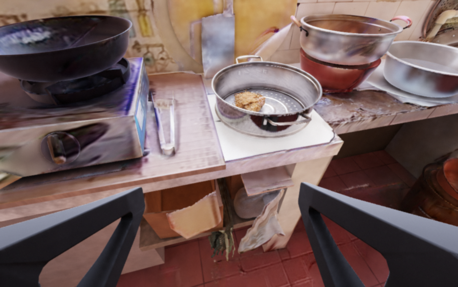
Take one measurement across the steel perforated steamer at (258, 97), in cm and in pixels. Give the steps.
True span ≈ 28.3 cm
Opposite edges: (211, 83), (311, 114)
Apparent span = sqrt((311 - 211)^2 + (114 - 83)^2) = 105 px
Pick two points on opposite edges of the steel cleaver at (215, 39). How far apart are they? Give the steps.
True span ≈ 11.8 cm
Opposite edges: (201, 39), (234, 39)
Apparent span = 234 - 201 = 33 px
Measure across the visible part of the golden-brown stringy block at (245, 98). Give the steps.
True span ≈ 9.9 cm
Opposite edges: (234, 95), (263, 105)
Apparent span = sqrt((263 - 234)^2 + (105 - 95)^2) = 31 px
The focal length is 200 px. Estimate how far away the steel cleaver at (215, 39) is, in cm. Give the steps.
Distance = focal length * true span / apparent span = 200 * 11.8 / 33 = 71.5 cm
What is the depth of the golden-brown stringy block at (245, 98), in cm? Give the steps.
Distance = focal length * true span / apparent span = 200 * 9.9 / 31 = 63.9 cm
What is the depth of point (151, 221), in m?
0.573
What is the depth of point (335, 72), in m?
0.635
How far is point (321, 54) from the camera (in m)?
0.621
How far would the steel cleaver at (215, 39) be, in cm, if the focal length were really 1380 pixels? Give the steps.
Distance = focal length * true span / apparent span = 1380 * 11.8 / 33 = 493.5 cm
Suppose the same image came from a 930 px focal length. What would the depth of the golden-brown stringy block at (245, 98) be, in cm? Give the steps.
Distance = focal length * true span / apparent span = 930 * 9.9 / 31 = 297.0 cm
